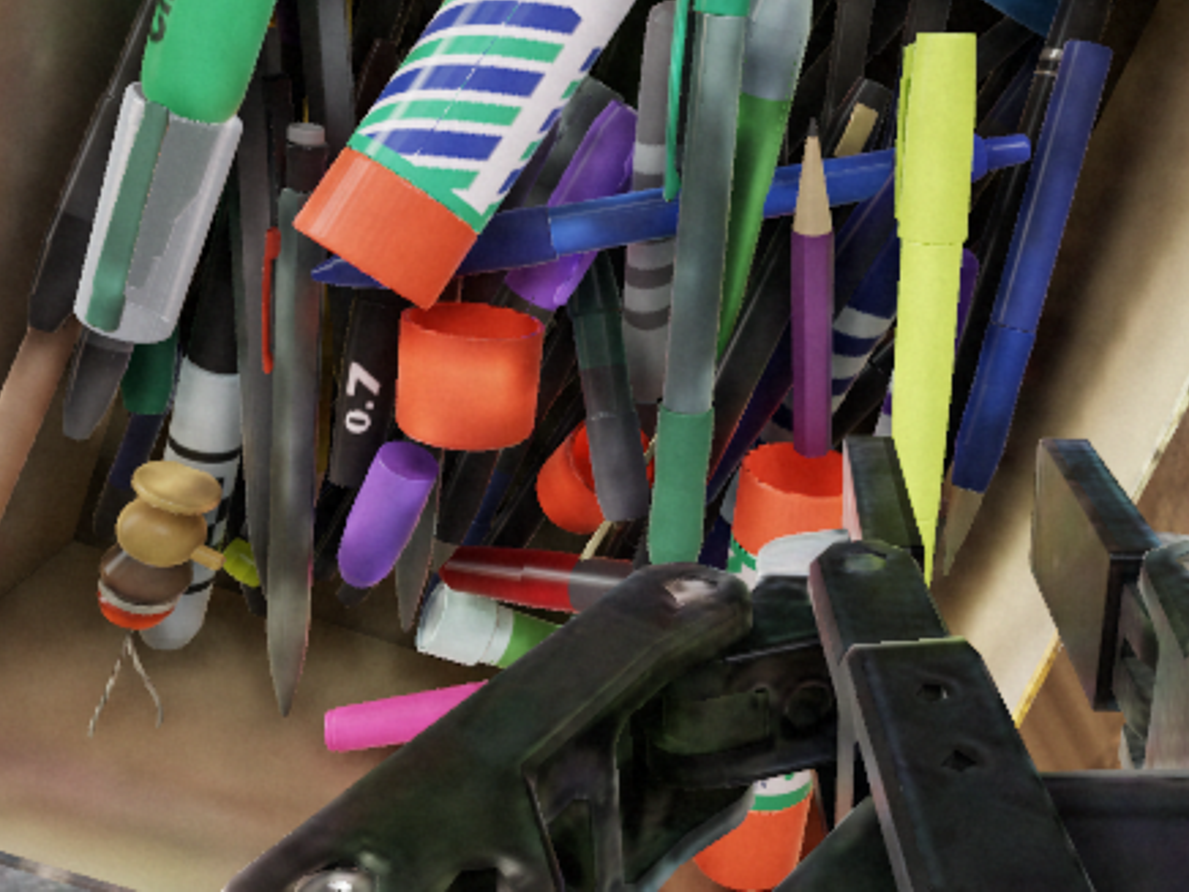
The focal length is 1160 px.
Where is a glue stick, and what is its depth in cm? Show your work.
Position in the image: (500, 47)
Opposite edges: (428, 25), (558, 111)
Size in pixels = √((558 − 428)² + (111 − 25)²) = 156 px
True size ≈ 2.5 cm
Depth = focal length × true size / size in pixels = 1160 × 2.5 / 156 = 18.6 cm
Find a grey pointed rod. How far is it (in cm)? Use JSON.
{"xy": [295, 489], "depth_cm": 23.7}
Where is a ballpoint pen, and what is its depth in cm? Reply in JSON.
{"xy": [683, 467], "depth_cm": 22.3}
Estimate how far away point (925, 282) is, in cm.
20.9
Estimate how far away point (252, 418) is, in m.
0.23
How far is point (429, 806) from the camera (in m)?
0.09
